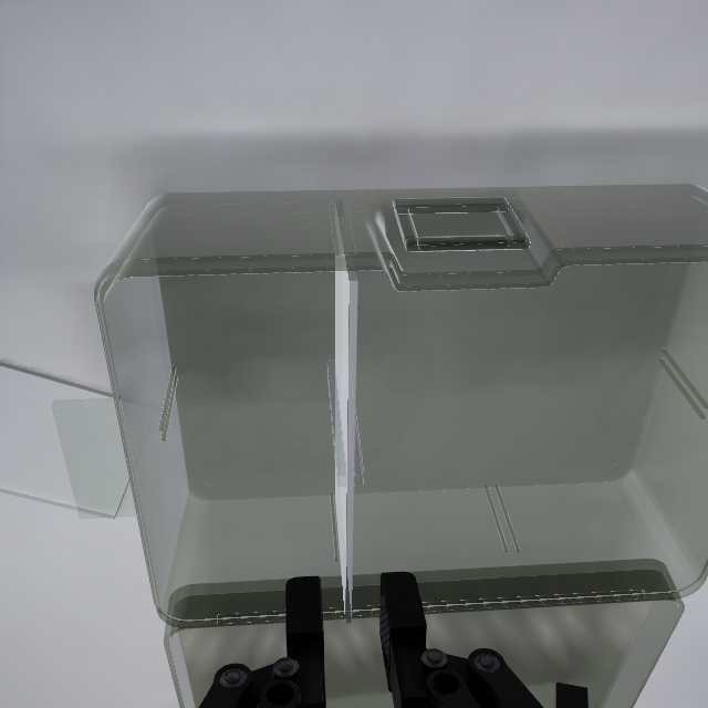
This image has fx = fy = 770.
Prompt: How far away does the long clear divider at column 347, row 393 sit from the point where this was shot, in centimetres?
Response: About 17.1 centimetres.

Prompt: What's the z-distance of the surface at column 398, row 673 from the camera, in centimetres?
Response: 15.3 centimetres or so.

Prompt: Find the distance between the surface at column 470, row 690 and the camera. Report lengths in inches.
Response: 5.9 inches from the camera.

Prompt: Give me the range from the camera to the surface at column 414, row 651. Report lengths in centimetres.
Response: I'd estimate 15.8 centimetres.

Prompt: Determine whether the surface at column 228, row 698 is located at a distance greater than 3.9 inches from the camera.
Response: Yes.

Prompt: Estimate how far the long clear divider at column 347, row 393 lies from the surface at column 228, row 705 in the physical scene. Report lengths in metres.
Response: Close to 0.067 metres.

